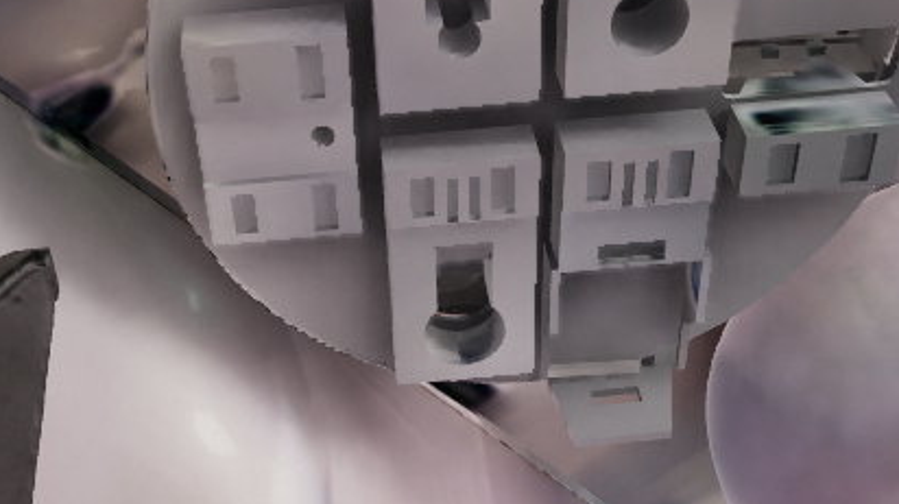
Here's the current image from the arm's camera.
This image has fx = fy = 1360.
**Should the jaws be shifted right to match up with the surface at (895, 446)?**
Yes.

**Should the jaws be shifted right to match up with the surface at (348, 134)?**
No.

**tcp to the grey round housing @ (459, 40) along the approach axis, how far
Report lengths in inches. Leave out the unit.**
2.1

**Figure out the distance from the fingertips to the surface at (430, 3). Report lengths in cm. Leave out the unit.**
5.4

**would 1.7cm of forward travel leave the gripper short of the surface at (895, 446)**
Yes.

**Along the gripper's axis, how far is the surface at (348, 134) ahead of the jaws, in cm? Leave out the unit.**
4.6

